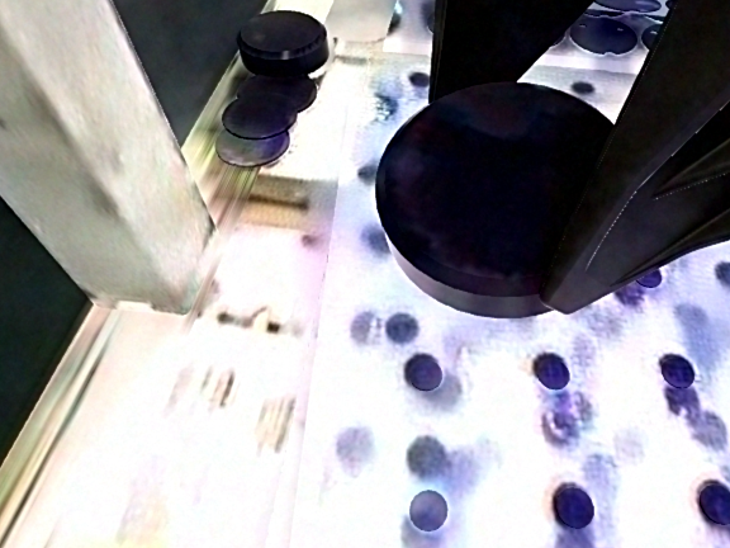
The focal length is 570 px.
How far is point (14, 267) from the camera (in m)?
0.30
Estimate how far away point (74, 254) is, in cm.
22.6
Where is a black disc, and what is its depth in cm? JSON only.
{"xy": [246, 112], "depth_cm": 34.2}
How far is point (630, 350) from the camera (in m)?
0.24
